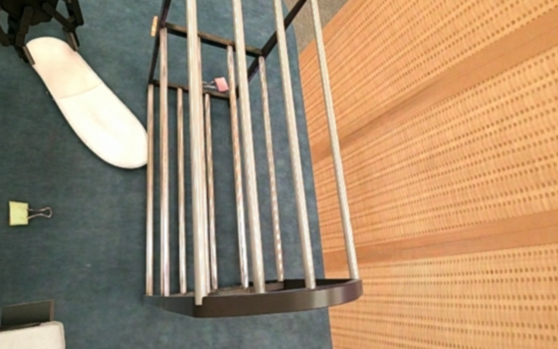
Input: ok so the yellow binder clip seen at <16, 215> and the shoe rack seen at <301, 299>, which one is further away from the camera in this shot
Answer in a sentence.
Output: The yellow binder clip is more distant.
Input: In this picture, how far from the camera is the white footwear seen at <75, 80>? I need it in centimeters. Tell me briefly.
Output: 59.0 centimetres from the camera.
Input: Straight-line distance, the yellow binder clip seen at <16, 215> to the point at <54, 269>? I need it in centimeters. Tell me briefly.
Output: Looks like 10.1 centimetres.
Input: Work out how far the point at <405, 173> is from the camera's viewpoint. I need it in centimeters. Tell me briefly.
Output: Roughly 90.9 centimetres.
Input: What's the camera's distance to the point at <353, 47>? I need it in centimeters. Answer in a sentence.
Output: The camera is 97.0 centimetres from the point at <353, 47>.
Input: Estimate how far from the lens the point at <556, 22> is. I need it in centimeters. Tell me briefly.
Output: Approximately 59.7 centimetres.
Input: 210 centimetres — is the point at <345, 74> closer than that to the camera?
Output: yes
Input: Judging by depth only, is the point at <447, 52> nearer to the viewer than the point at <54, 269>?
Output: no
